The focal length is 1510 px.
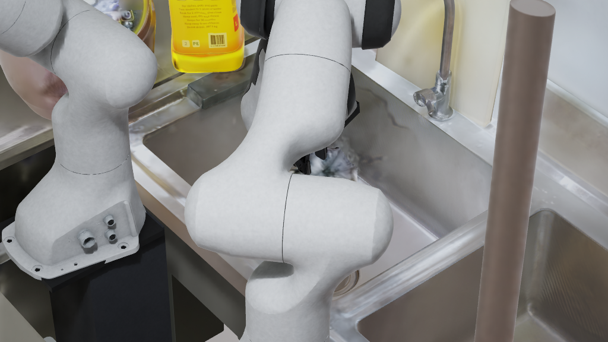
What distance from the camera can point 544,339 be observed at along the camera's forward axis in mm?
2479

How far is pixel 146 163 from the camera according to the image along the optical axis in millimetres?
2450

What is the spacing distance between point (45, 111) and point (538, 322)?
0.880 meters

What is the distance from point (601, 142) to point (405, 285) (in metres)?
0.396

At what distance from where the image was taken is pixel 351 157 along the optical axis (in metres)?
2.777

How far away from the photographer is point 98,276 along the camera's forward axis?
230.1cm

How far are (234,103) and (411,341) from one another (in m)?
0.554

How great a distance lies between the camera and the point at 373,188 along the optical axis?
6.028 ft

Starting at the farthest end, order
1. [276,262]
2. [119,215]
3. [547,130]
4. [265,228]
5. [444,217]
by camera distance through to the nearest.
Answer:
[444,217]
[547,130]
[119,215]
[276,262]
[265,228]

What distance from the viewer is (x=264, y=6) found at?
1957mm

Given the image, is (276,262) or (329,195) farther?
(276,262)

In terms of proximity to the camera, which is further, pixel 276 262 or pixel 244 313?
pixel 244 313

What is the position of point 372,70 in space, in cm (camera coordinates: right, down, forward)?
(12.0, -17.6, 264.2)

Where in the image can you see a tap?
[443,94]

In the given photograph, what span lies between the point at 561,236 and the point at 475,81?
0.306 m

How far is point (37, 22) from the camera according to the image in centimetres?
196.1

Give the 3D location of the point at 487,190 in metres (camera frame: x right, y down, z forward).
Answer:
(0.303, 0.033, 2.489)

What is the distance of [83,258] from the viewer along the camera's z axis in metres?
2.265
